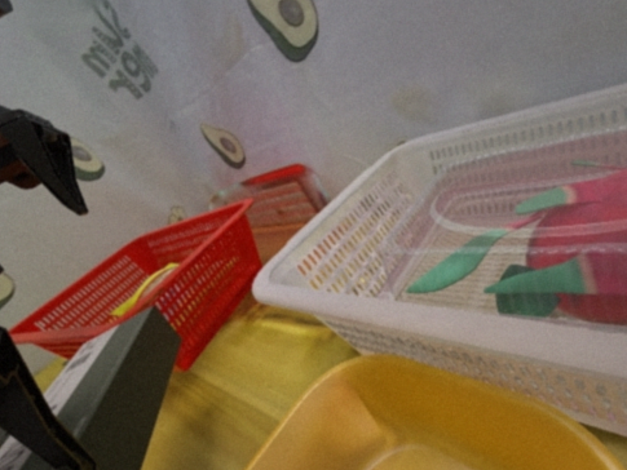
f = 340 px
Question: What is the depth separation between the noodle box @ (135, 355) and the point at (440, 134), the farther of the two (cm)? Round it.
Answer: The gap is 9 centimeters.

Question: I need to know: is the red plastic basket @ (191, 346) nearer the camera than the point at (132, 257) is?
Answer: yes

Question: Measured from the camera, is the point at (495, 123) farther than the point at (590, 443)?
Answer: yes

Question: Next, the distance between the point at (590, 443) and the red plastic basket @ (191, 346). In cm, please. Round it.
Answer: Somewhere around 38 centimeters.

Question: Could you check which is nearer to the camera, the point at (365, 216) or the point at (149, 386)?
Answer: The closer one is the point at (149, 386).

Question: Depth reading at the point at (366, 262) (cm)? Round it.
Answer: Approximately 31 centimeters.

